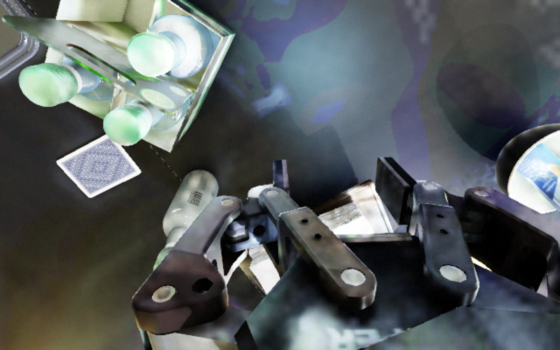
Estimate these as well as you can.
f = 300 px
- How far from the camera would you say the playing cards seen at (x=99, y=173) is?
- Approximately 39.4 cm
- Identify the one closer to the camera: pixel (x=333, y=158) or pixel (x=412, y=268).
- Pixel (x=412, y=268)
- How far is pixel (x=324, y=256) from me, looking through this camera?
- Approximately 8.2 cm
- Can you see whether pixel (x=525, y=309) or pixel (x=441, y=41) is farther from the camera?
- Pixel (x=441, y=41)
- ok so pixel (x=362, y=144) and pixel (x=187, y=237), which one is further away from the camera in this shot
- Pixel (x=362, y=144)
